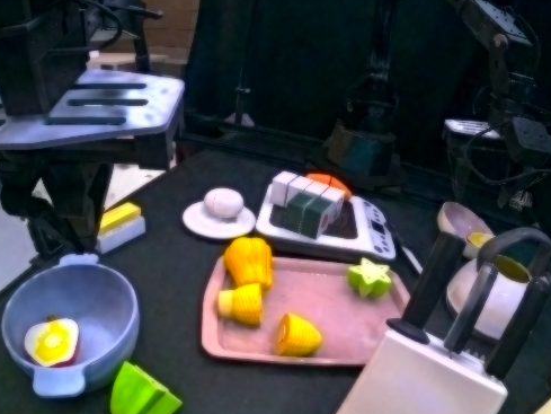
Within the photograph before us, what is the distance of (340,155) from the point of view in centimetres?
65.2

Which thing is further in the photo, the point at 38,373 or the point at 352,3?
the point at 352,3

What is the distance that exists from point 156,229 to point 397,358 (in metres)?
0.373

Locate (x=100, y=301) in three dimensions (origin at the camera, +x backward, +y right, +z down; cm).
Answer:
(-30.0, -16.7, 8.5)

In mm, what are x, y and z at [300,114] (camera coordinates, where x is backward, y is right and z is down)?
(-854, 58, -228)

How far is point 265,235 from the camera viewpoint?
411 millimetres

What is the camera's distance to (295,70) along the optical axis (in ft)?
2.636

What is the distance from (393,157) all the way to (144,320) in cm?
68.3

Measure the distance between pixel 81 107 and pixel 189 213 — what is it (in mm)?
337

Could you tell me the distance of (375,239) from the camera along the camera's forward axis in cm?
43.8

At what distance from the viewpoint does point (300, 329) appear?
280 mm

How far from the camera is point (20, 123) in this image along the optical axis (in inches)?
5.32

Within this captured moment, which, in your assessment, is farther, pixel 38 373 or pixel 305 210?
pixel 305 210

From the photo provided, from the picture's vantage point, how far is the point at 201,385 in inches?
10.14

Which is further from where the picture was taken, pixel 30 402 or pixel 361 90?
pixel 361 90

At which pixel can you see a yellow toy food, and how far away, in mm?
[290, 334], 275 mm

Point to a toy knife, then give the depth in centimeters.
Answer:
[462, 329], 16.3 centimeters

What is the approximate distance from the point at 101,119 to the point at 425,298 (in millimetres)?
172

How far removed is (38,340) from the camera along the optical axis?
0.237 metres
